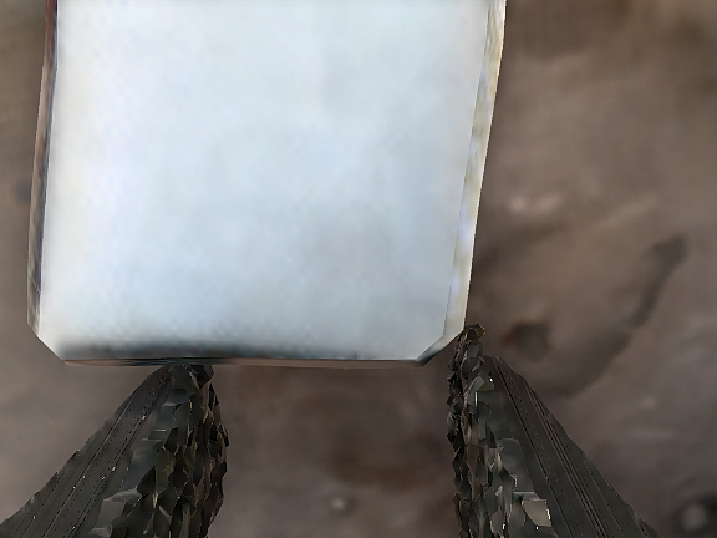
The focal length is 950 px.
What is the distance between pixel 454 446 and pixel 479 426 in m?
0.019

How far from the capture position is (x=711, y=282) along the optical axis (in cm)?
11.7

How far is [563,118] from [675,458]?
5.0 centimetres

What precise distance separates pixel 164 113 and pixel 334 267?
0.018m

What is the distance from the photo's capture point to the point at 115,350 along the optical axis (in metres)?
0.079

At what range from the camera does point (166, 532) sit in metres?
0.083

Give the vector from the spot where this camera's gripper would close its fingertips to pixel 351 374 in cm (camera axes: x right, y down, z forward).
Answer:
(0.1, 0.0, 1.5)

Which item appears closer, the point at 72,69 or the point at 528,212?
the point at 72,69

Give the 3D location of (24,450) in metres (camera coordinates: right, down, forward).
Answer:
(-0.044, 0.024, 0.126)

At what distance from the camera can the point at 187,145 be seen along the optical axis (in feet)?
0.238

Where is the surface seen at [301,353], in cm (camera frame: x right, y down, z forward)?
(-0.5, 0.7, 7.9)

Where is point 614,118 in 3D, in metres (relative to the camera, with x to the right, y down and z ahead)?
(0.029, -0.017, 0.110)

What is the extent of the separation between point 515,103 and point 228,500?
0.065 m

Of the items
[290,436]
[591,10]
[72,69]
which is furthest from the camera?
[290,436]

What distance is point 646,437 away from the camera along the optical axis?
126mm

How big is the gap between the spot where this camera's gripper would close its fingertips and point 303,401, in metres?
0.018

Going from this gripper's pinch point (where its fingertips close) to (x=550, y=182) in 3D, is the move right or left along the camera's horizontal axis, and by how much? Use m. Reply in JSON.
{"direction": "right", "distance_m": 0.025}

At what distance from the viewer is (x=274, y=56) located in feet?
0.231

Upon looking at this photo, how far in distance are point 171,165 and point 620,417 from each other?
7.6 cm

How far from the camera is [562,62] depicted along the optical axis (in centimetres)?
10.7

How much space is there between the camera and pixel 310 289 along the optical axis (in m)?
0.077

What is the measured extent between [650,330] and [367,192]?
0.060 metres

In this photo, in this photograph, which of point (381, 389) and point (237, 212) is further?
point (381, 389)

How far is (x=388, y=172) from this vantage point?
7.3cm

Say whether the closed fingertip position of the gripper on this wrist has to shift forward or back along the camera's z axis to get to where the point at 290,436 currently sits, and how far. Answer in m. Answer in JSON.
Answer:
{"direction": "forward", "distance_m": 0.018}

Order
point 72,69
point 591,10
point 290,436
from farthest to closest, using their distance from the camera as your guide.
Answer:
1. point 290,436
2. point 591,10
3. point 72,69

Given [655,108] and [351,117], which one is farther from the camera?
[655,108]
